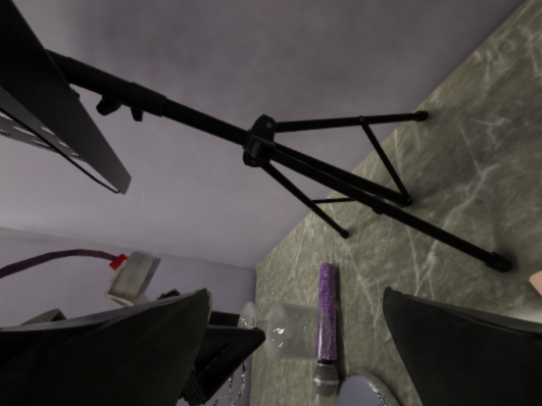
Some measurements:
depth of the black music stand at pixel x=17, y=84
(in inches) Just the number.
5.0
depth of the clear wine glass at pixel x=296, y=333
(in inches) Just the number.
11.1
depth of the spot at pixel x=286, y=23
(in inches) Just the number.
12.8
depth of the spot at pixel x=361, y=154
(in inches) Just the number.
20.0
depth of the spot at pixel x=515, y=61
(in inches) Just the number.
10.7
